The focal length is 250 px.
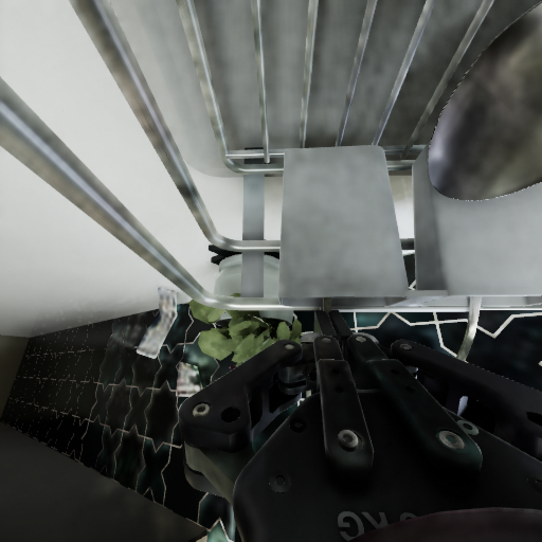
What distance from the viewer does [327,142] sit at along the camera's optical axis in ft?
0.64

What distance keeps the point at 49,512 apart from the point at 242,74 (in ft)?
2.57

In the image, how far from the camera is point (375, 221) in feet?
0.45

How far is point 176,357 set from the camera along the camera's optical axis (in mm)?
624

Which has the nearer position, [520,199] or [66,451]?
[520,199]

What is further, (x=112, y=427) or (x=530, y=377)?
(x=112, y=427)

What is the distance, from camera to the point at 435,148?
124 mm

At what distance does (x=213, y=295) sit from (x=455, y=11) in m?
0.20

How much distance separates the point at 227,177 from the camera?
225 millimetres

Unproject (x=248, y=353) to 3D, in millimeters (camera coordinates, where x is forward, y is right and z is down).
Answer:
(249, -23, 82)

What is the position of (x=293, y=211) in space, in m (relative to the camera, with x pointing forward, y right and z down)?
(0.141, 0.013, -0.034)

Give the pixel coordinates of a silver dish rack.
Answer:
[57, 162]

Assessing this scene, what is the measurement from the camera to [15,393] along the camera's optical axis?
50.69 inches

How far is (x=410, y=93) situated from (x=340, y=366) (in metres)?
0.18

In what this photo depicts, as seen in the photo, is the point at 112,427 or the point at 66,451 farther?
the point at 66,451

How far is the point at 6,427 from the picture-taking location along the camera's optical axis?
3.840 feet

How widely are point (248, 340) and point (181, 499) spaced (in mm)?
467

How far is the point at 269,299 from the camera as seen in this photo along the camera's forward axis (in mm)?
170
